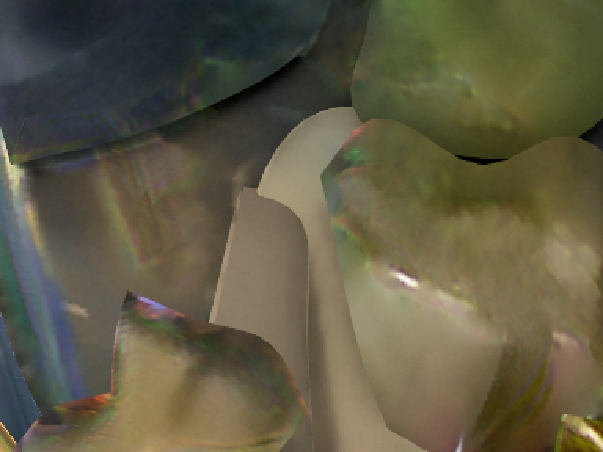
- Which would the camera see as farther away: the surface at 264,32 or the surface at 504,325? Reply in plain English.
- That would be the surface at 264,32.
- In this picture, how far from the camera is the surface at 76,116? Reply in plain English.
- It's about 42.0 centimeters away.
- Estimate depth: the surface at 361,411. Reply in plain English.
- 34.3 centimeters.
- camera to the surface at 410,400 distance pls
Reply in plain English.
- I'd say 33.7 centimeters.
